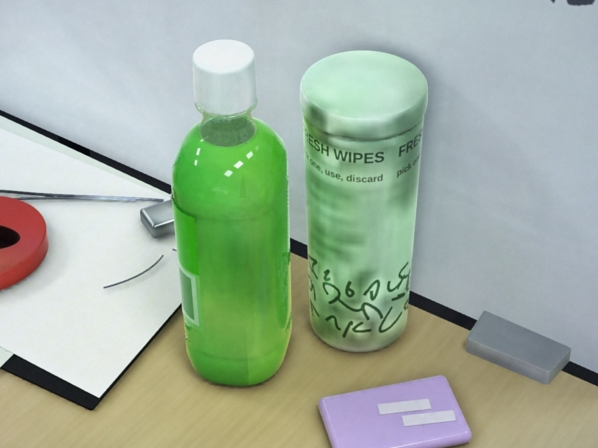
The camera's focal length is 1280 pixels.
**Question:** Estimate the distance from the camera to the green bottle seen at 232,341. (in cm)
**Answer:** 72.7 cm

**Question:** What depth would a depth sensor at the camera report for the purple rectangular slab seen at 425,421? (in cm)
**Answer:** 71.9 cm

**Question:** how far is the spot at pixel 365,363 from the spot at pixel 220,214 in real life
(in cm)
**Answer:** 15.7 cm

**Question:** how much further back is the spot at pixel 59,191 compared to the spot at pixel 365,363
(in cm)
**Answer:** 12.7 cm

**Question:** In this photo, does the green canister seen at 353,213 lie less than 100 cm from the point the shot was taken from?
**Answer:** yep

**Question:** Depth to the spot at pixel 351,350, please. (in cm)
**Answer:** 77.3 cm

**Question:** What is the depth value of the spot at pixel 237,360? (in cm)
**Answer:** 73.7 cm

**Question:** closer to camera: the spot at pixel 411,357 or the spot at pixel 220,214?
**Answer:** the spot at pixel 220,214

